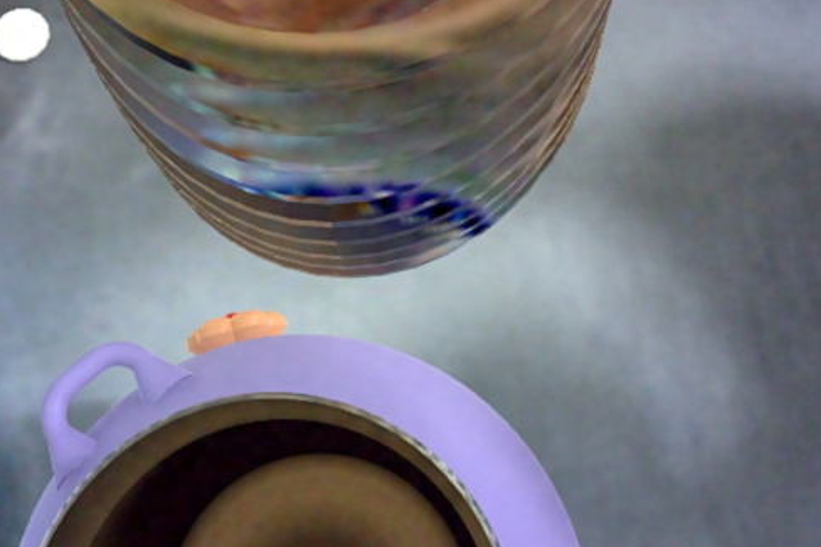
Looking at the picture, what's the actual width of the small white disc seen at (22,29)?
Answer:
About 1.6 centimeters.
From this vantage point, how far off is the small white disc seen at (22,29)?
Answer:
The depth is 32.1 centimeters.
